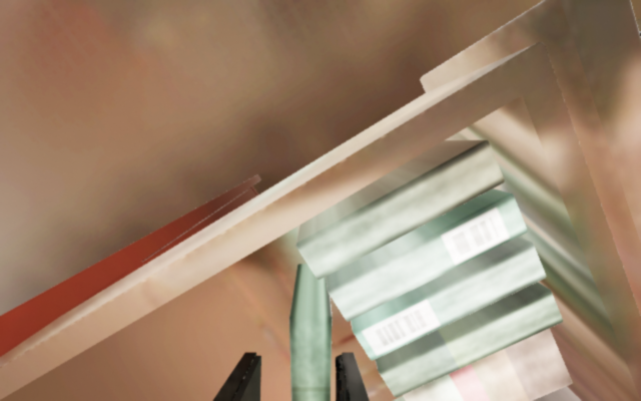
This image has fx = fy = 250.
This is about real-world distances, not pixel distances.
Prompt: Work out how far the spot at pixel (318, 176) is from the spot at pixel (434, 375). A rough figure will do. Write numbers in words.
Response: twelve centimetres

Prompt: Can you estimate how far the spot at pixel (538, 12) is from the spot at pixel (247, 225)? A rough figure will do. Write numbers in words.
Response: eleven centimetres

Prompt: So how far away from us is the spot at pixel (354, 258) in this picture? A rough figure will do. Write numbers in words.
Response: eleven centimetres

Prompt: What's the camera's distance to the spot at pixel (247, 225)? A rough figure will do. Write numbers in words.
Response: nine centimetres

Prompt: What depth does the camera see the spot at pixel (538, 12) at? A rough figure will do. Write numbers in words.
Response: eight centimetres

